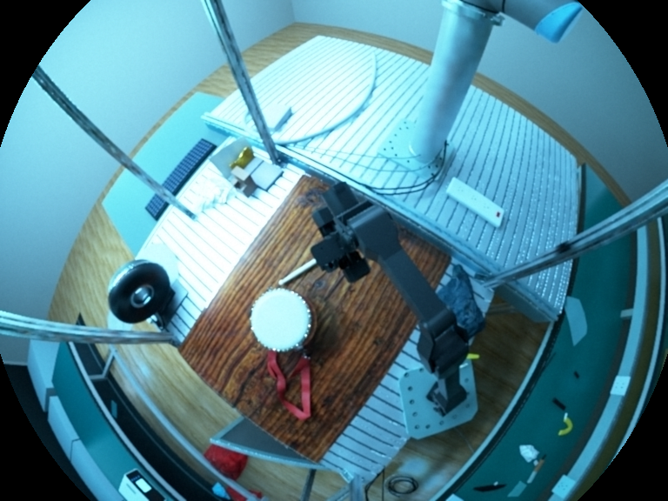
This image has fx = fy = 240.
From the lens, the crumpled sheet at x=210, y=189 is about 82.7 cm away.
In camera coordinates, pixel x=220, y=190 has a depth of 83.0 cm.
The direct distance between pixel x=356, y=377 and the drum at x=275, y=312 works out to 30.6 cm.
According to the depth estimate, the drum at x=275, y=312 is 59.1 cm from the camera.
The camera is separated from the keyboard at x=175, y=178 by 90.5 cm.
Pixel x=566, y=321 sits 61.9 cm from the camera.
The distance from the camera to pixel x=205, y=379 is 64.3 cm.
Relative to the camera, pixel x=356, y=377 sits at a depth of 63.9 cm.
